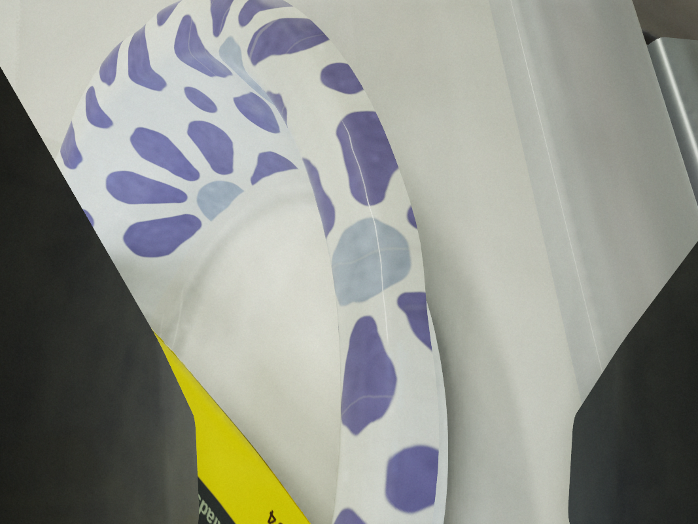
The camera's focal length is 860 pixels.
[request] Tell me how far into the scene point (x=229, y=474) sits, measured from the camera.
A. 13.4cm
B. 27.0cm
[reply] A.
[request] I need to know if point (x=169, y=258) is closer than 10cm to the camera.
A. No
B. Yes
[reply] A.
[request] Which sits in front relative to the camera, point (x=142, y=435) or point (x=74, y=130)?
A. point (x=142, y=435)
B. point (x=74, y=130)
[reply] A.
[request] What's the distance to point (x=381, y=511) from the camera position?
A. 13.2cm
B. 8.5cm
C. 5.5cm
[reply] B.
